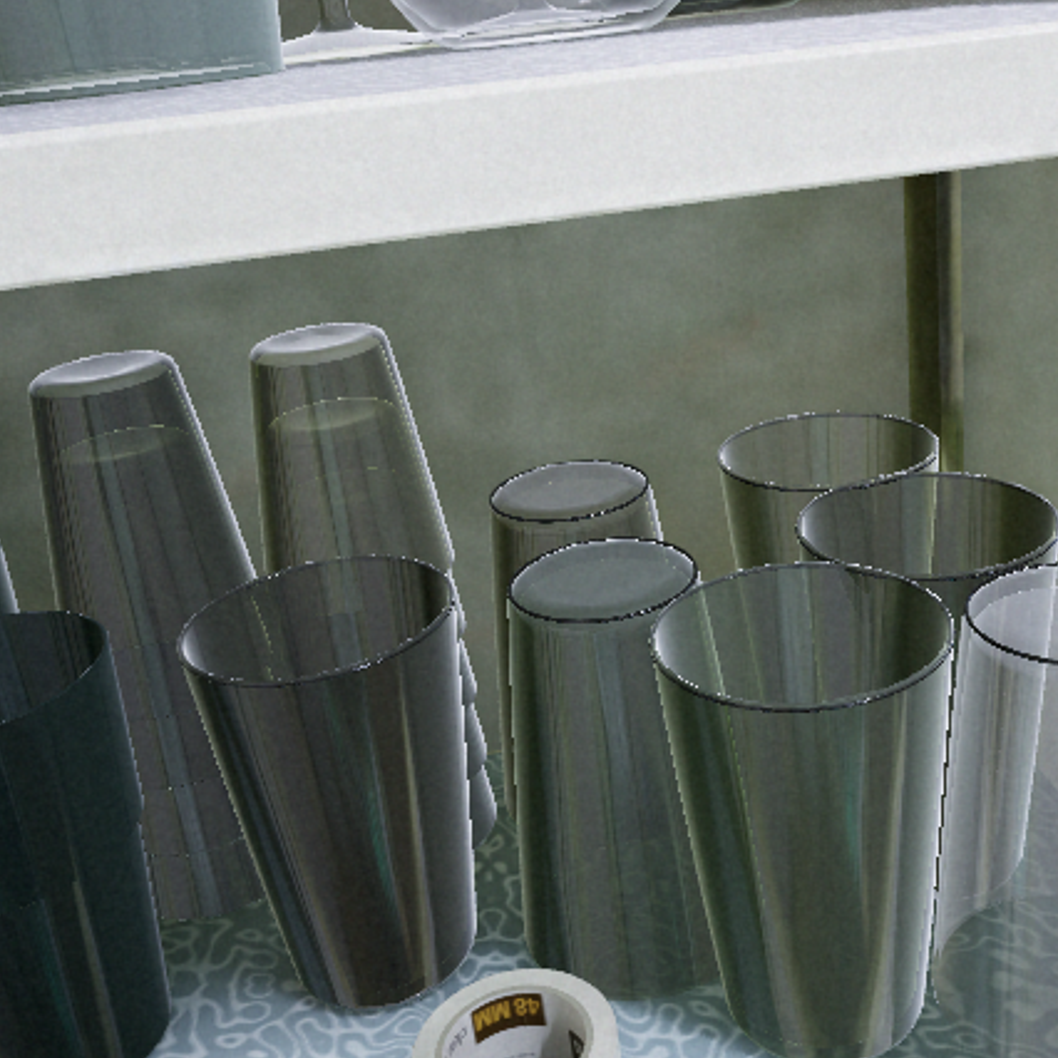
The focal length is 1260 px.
Q: Edge to edge, how wide is the transparent drinking glasses at <855, 795>?
A: From the image, the width of the transparent drinking glasses at <855, 795> is estimated at 74 mm.
Q: Tell me the distance between the camera and the transparent drinking glasses at <855, 795>.
A: The range from the camera to the transparent drinking glasses at <855, 795> is 340 mm.
Q: How far does the transparent drinking glasses at <855, 795> extend at its longest?
A: The longest visible dimension of the transparent drinking glasses at <855, 795> is 150 mm.
